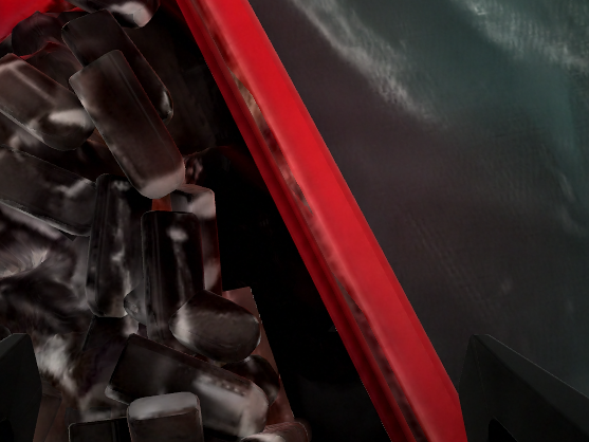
the red plastic tray seen at (319, 217) from gripper fingertips = 2.5 in
the dark rounded rectangular block seen at (132, 129) from gripper fingertips = 4.0 in
pixel (179, 241) forward offset from the fingertips along the gripper's pointing direction = 3.1 in
pixel (390, 347) distance to camera = 6.3 in
